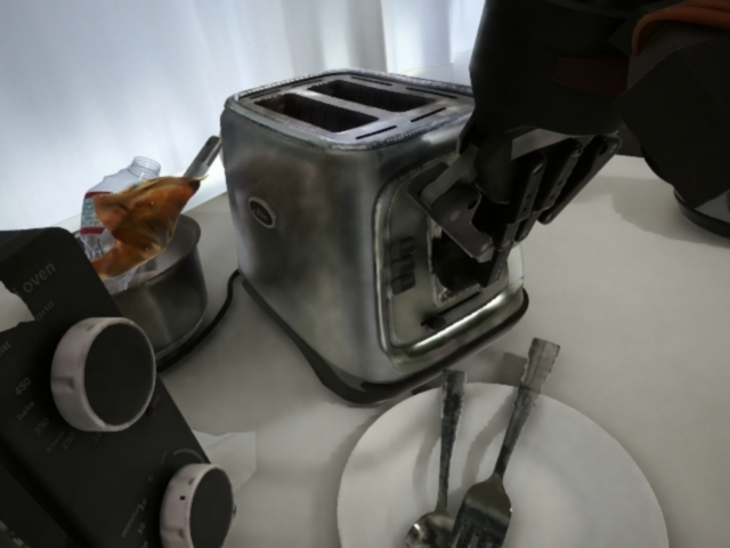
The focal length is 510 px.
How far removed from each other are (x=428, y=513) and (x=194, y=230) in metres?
0.309

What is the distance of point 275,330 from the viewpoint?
458 mm

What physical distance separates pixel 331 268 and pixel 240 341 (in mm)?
166

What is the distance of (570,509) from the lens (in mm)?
290

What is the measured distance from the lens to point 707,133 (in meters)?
0.127

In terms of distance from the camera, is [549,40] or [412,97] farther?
[412,97]

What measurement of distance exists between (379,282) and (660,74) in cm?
20.5

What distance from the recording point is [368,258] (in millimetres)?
311

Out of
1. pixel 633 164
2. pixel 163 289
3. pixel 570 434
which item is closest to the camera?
pixel 570 434

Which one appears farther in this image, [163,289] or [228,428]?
[163,289]

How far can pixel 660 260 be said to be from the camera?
1.603 ft

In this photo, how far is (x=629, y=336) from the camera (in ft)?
1.336

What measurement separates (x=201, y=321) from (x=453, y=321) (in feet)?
0.800

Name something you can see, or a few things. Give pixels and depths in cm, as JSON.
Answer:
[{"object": "silver fork", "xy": [481, 516], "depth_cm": 28.2}, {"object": "silver spoon", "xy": [437, 537], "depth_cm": 28.1}, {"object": "orange packet", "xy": [127, 247], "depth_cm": 36.6}]

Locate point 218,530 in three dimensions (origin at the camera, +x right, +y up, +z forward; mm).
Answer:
(-68, -119, 238)

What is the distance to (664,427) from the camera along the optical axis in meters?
0.333

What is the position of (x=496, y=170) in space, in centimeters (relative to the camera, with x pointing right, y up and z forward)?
(5.9, 4.6, 23.1)

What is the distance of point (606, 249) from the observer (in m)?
0.515
